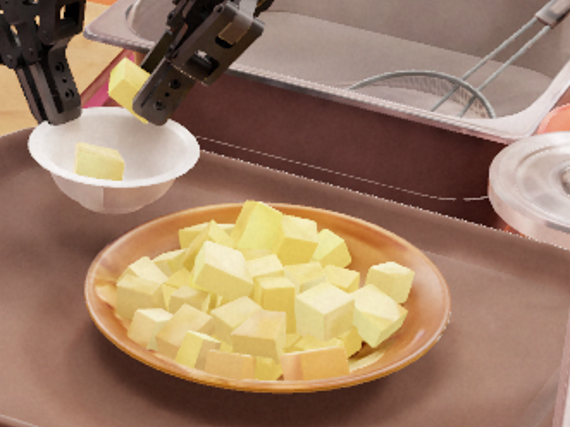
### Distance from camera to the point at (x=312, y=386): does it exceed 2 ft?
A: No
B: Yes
B: Yes

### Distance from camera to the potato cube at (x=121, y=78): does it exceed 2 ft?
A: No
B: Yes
B: Yes

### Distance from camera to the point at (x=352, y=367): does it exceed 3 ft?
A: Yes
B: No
A: Yes

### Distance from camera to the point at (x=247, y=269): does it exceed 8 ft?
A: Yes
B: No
B: No

